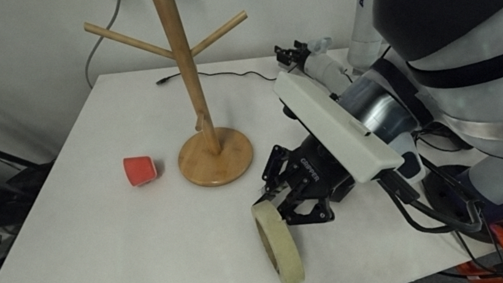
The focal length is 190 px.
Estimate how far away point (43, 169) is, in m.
0.759
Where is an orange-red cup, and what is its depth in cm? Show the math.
Pixel: (143, 171)
Opposite edges: (135, 157), (144, 182)
Apparent size = √((144 - 135)² + (182 - 157)²) = 27 px
Real size ≈ 5.1 cm
Distance from the camera = focal length · real size / apparent size = 190 · 5.1 / 27 = 35.9 cm
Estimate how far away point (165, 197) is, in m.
0.363
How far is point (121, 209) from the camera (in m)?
0.348
